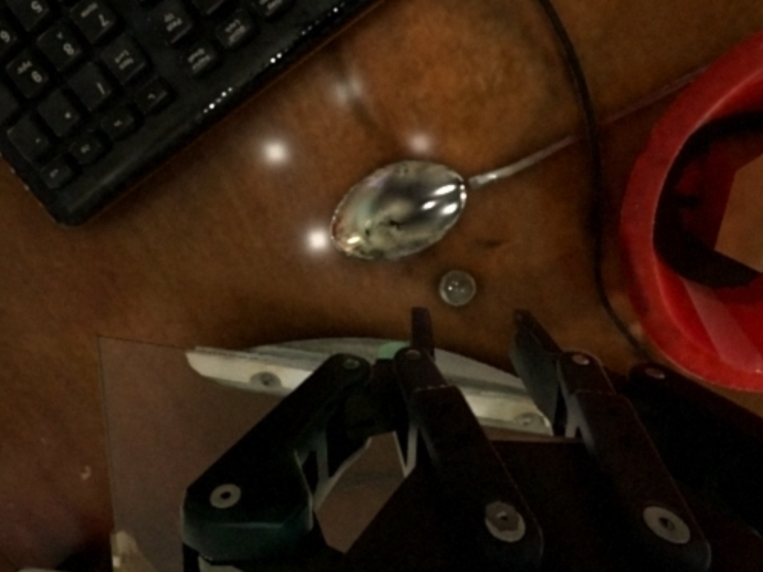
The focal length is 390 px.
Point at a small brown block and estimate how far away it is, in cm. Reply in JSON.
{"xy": [740, 169], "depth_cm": 16.6}
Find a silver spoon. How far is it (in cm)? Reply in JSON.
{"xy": [399, 213], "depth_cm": 19.3}
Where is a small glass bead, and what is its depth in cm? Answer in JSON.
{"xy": [457, 292], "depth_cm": 19.8}
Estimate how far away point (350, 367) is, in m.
0.111
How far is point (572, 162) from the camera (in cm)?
19.0
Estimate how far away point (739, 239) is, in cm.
17.3
